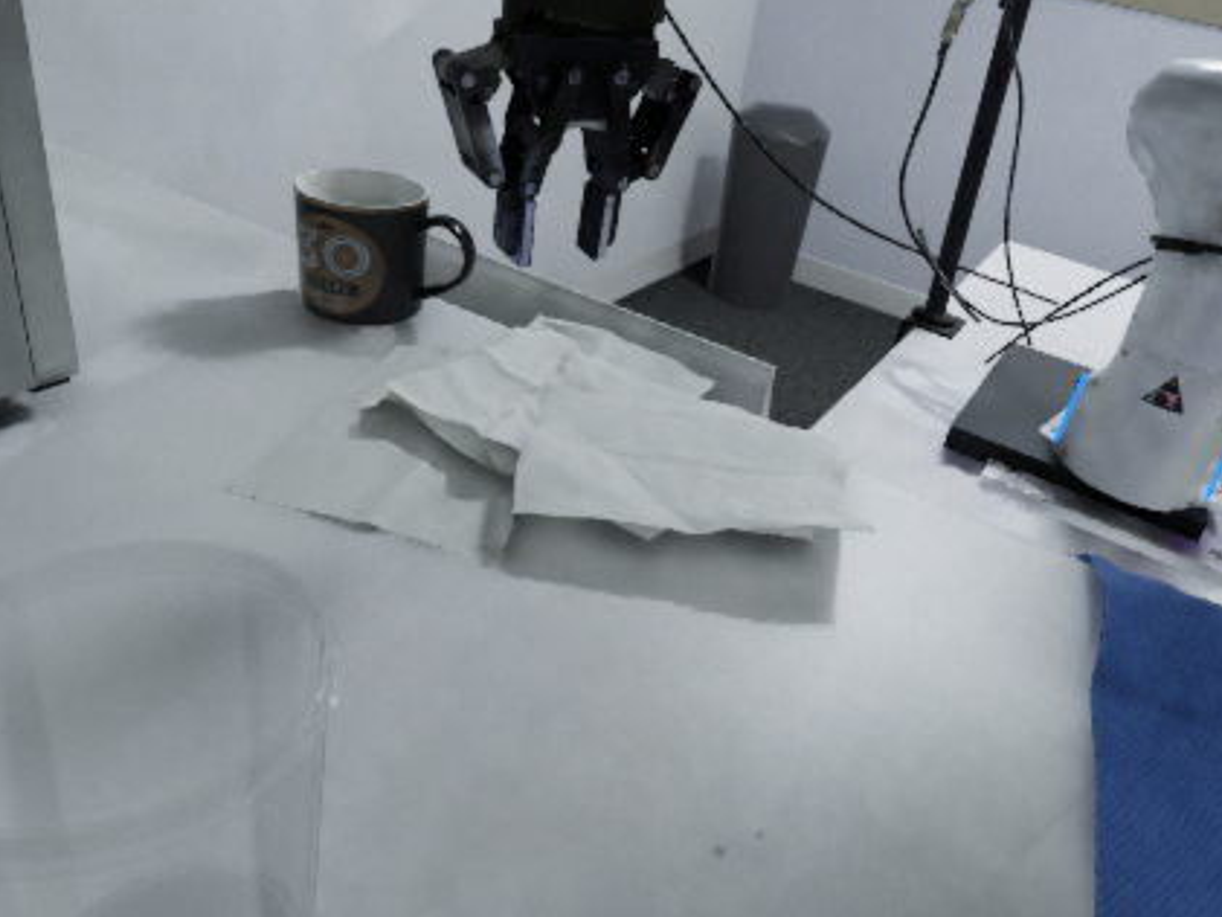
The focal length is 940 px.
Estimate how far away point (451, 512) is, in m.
0.507
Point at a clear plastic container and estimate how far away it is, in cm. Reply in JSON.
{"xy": [97, 770], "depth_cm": 28.4}
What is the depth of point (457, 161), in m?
2.195
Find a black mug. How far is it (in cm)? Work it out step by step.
Location: (364, 259)
Endpoints: (296, 248), (475, 248)
Span in the image = 475 - 296 = 179 px
Physical span ≈ 12.3 cm
Distance from the camera = focal length × physical span / span in the image = 940 × 12.3 / 179 = 64.6 cm
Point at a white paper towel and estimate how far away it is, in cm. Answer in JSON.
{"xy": [323, 471], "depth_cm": 51.5}
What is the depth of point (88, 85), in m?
1.407
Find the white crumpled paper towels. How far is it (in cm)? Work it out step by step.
Location: (593, 451)
Endpoints: (522, 445), (843, 483)
Span in the image = √((843 - 522)² + (483 - 445)²) = 323 px
Physical span ≈ 19.4 cm
Distance from the camera = focal length × physical span / span in the image = 940 × 19.4 / 323 = 56.5 cm
